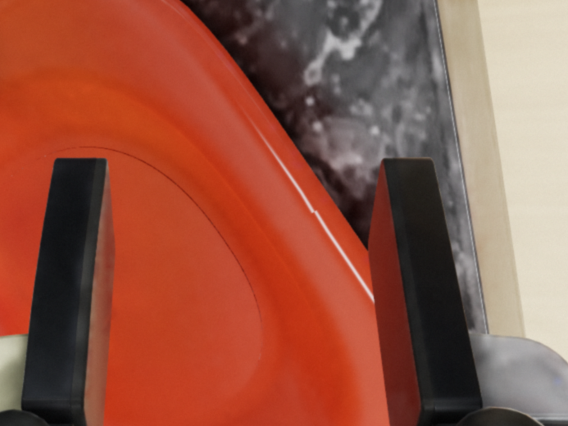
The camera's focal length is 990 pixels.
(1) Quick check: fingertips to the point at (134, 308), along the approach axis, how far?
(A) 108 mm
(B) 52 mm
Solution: (B)
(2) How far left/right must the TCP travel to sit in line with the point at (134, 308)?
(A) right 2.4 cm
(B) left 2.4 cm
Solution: (B)
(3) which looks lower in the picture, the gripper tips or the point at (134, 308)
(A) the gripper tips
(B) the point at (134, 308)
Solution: (B)
